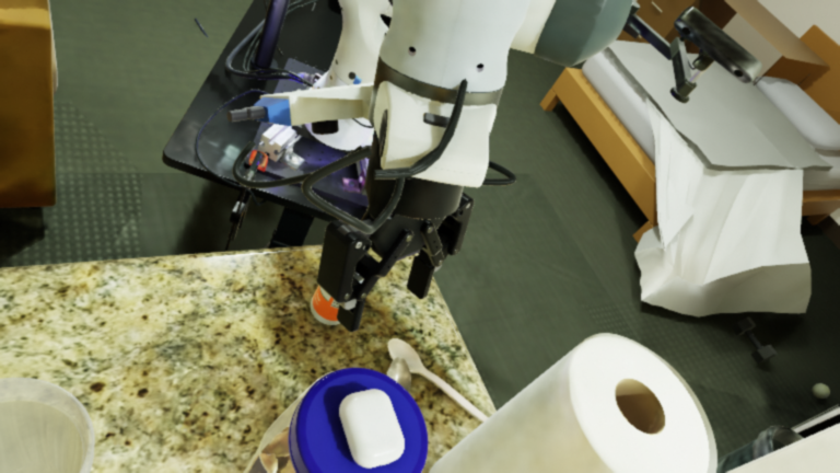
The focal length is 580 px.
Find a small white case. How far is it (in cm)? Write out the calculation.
Location: (370, 422)
Endpoints: (359, 392), (383, 464)
Size in the image = √((383 - 359)² + (464 - 392)²) = 76 px
True size ≈ 5.8 cm
Distance = focal length × true size / size in the image = 580 × 5.8 / 76 = 44.3 cm
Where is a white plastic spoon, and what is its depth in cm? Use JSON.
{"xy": [415, 367], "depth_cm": 73.7}
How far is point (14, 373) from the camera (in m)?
0.551
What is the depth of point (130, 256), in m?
1.752
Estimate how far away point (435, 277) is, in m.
2.219
